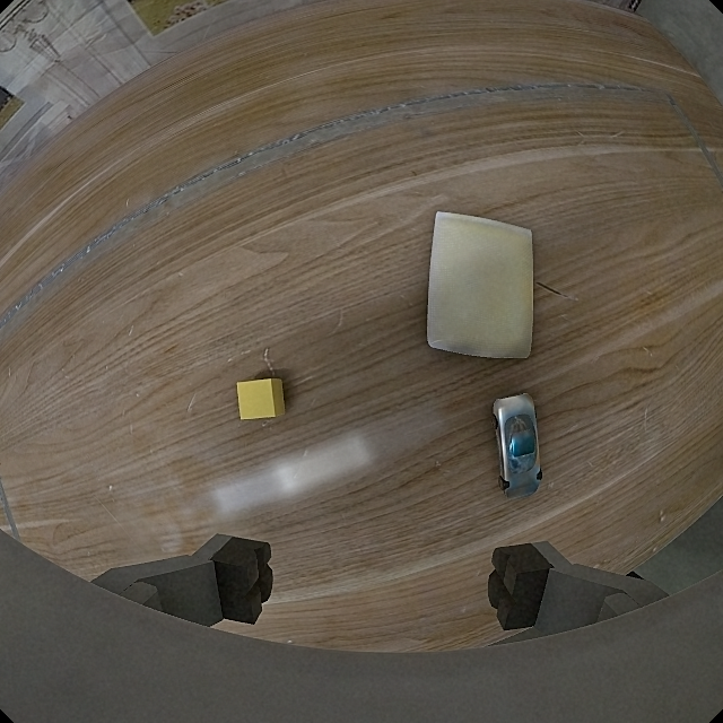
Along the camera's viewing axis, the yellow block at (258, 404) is 8.5 inches out.
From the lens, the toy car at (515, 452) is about 8.3 inches away.
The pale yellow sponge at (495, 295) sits 8.6 inches from the camera.
